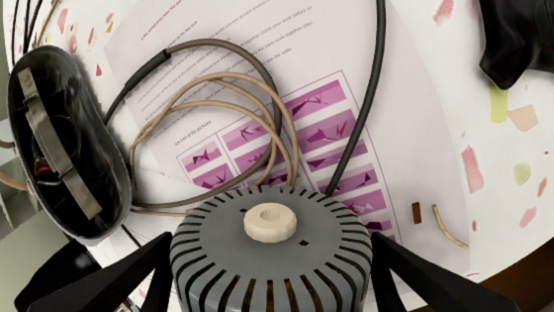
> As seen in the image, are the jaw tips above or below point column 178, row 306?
Above.
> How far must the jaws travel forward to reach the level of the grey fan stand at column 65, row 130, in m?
Approximately 0.094m.
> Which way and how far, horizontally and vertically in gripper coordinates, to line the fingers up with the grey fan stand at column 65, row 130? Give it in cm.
21.3cm left; 4.5cm up.
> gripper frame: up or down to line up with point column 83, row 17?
Up.
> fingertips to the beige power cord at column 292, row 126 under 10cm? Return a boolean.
True
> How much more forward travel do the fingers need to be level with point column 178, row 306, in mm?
Approximately 74mm.
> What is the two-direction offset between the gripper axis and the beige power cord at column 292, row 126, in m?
0.011m right; 0.047m up.
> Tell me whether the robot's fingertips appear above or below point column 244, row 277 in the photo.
Above.
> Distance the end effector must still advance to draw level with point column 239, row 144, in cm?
Approximately 5.4cm.
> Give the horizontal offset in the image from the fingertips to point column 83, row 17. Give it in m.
0.185m left.
